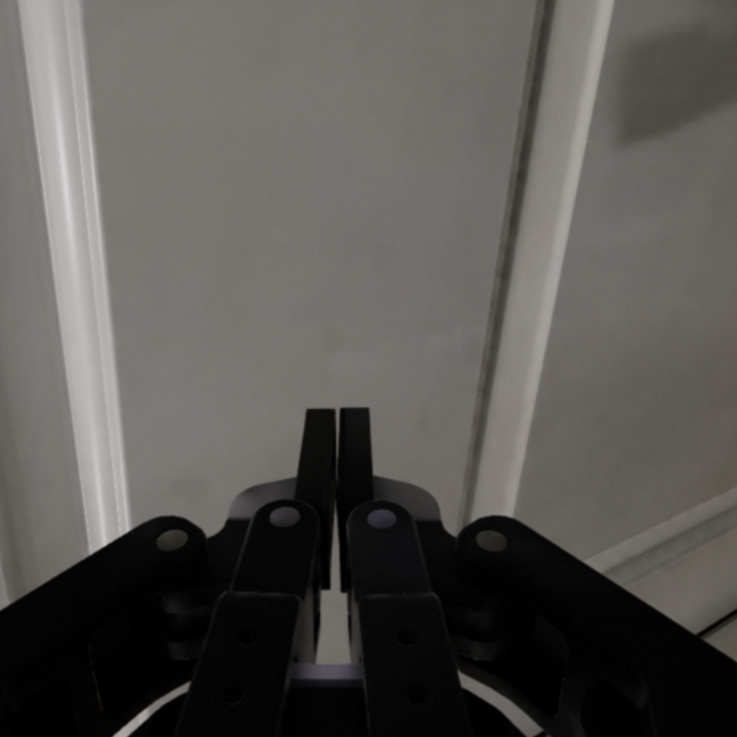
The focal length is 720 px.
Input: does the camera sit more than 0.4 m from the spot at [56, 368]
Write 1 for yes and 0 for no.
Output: 0
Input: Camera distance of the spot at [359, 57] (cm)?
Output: Approx. 25.1 cm
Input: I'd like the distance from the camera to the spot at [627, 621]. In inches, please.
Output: Approx. 4.1 in
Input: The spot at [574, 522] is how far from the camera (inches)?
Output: Approx. 19.0 in
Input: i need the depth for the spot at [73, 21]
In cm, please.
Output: Approx. 19.9 cm
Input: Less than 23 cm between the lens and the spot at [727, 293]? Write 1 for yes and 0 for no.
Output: 0
